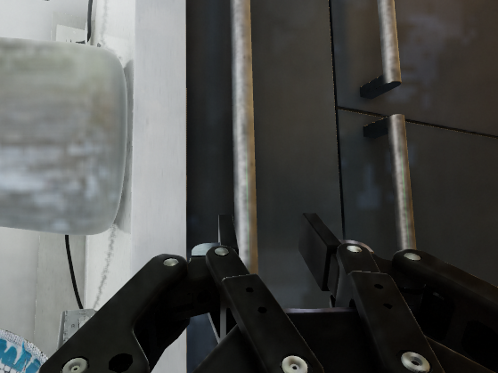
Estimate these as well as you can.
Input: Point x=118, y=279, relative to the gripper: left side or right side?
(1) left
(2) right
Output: (1) left
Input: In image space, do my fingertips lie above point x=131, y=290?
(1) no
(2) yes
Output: (2) yes
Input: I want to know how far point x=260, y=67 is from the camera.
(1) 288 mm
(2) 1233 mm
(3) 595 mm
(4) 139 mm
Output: (1) 288 mm
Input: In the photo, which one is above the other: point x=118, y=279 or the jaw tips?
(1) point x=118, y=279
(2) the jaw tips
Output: (2) the jaw tips
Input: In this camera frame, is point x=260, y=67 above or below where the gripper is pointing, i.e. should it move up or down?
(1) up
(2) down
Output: (1) up
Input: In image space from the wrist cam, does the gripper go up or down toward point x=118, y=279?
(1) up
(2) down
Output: (2) down
